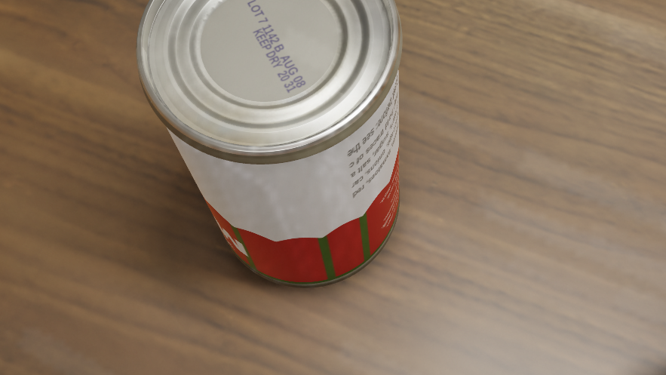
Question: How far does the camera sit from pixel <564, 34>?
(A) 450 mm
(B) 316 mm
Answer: (B)

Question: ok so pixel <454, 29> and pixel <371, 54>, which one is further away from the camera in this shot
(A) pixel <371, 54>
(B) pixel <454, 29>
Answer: (B)

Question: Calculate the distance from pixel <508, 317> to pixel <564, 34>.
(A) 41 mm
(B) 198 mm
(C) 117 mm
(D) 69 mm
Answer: (C)

